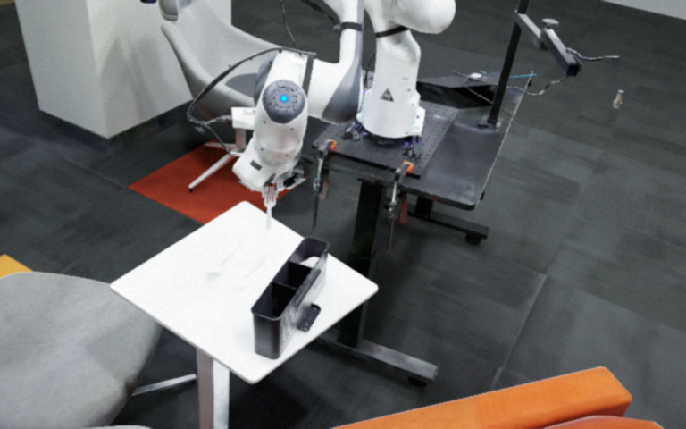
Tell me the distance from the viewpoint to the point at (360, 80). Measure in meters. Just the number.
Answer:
1.00
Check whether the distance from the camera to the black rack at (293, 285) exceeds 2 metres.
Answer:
No.
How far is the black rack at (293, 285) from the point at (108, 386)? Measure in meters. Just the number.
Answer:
0.52
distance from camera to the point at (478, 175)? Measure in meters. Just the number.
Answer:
1.52
